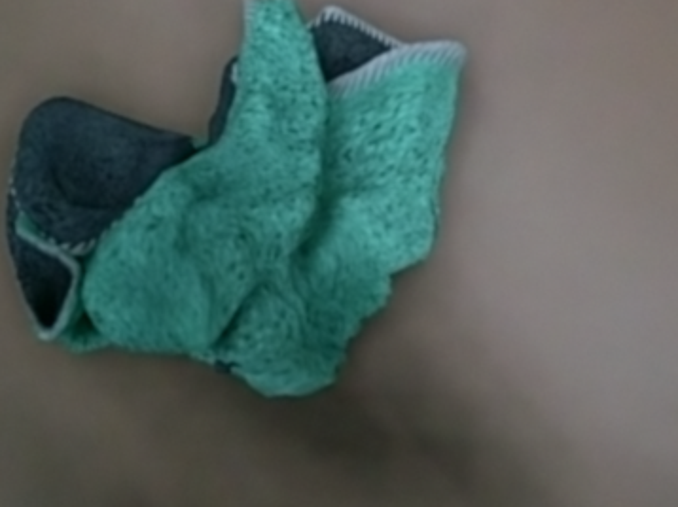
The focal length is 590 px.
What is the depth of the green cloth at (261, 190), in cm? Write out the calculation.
Actual size: about 13.8 cm
Opposite edges: (19, 135), (437, 231)
Size in pixels = sqrt((437 - 19)^2 + (231 - 135)^2) = 429 px
Distance from the camera = focal length * actual size / size in pixels = 590 * 13.8 / 429 = 19.0 cm
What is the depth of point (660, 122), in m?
0.21
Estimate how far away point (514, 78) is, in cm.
20.9
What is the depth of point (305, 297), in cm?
17.9
